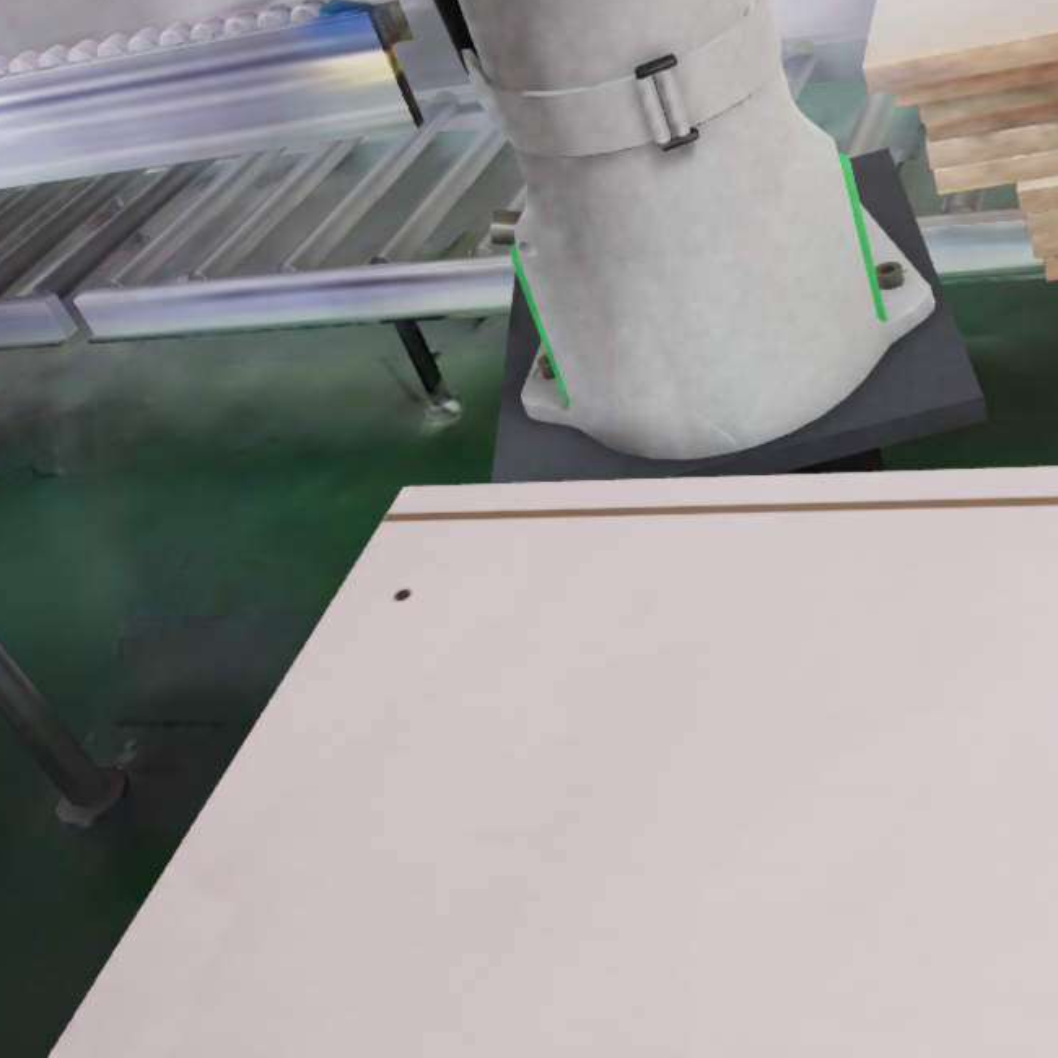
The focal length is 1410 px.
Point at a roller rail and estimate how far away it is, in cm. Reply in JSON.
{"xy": [344, 95], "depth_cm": 134.3}
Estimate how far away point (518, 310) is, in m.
0.713
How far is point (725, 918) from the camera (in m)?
0.352
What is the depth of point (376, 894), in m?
0.380
